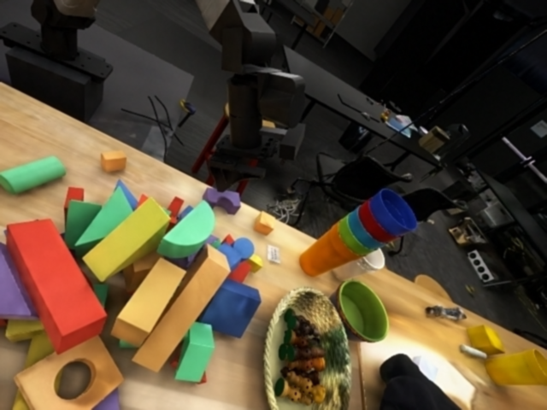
(1) Judging from the image, how far is the yellow block at (141, 231) from the chessman at (320, 352)? Roughly is fine.
Solution: 36 centimetres
(2) What's the distance to the yellow block at (141, 231) from the camera position? Roughly is fine.
Solution: 29 centimetres
(3) Figure out the depth difference between the chessman at (320, 352) and the closer orange rectangular block at (179, 322)
Roughly is fine.
Solution: 14 centimetres
(4) Could you estimate how much farther the blue cup at (389, 215) is from the camera than the long red block at (67, 300)? Roughly is fine.
Solution: 17 centimetres
(5) Say which is nearer to the lens: the point at (313, 92) or the point at (194, 358).
Solution: the point at (194, 358)
